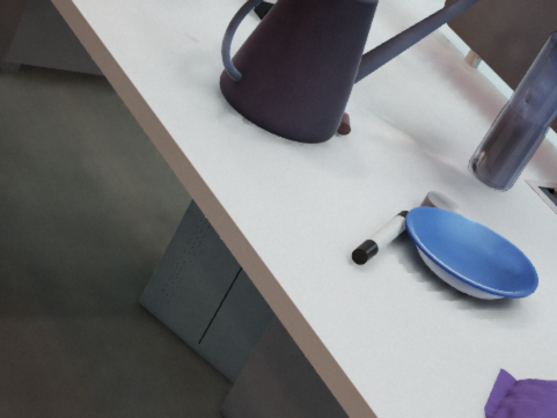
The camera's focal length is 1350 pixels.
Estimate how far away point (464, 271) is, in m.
1.42
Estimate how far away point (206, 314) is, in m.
2.40
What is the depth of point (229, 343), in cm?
238.6
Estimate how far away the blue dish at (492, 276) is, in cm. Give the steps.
True size ≈ 15.3 cm
Edges: (405, 224), (536, 290)
Apparent size = √((536 - 405)² + (290 - 224)²) = 147 px
Distance = focal length · true size / apparent size = 1350 · 15.3 / 147 = 140.5 cm
